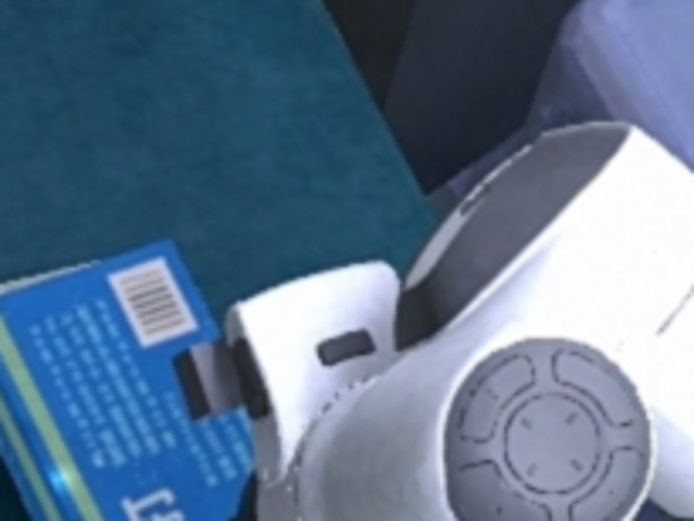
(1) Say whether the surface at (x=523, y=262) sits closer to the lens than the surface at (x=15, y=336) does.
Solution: yes
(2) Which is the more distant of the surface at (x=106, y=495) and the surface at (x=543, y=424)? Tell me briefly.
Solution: The surface at (x=106, y=495) is the farther one.
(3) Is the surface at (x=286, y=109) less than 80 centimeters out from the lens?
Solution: no
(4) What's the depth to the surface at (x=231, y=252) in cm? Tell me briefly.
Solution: Roughly 176 centimeters.
